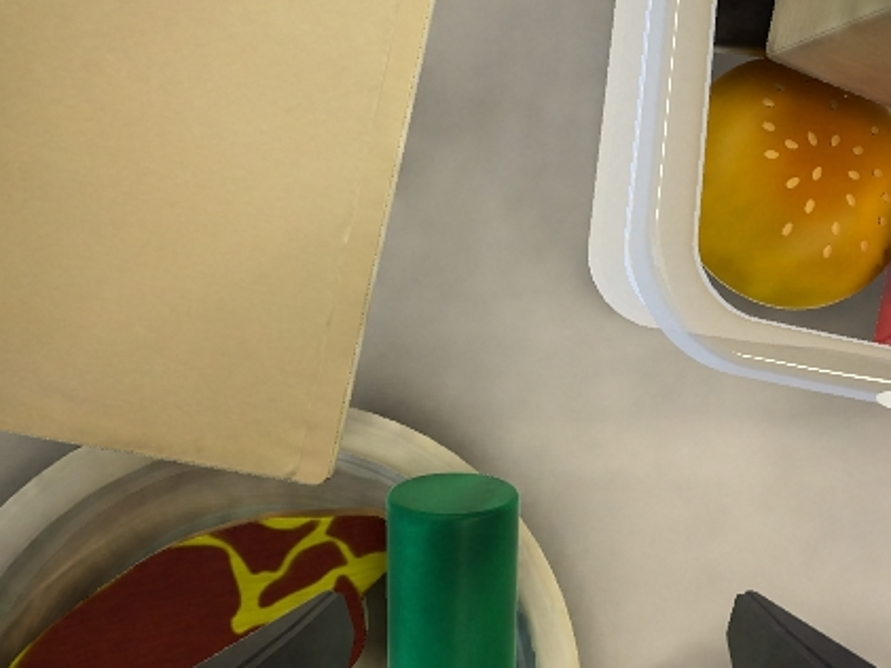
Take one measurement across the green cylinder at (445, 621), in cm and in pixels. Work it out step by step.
Physical span ≈ 2.8 cm
Endpoints: (387, 621), (516, 621)
Span in pixels = 516 - 387 = 129 px
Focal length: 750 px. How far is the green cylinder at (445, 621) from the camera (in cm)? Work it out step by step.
Depth = focal length × physical span / span in pixels = 750 × 2.8 / 129 = 16.3 cm
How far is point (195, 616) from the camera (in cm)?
17.2
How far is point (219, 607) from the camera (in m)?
0.173
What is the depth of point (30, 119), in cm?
6.6
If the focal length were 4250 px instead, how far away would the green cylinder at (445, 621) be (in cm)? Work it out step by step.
Depth = focal length × physical span / span in pixels = 4250 × 2.8 / 129 = 92.2 cm
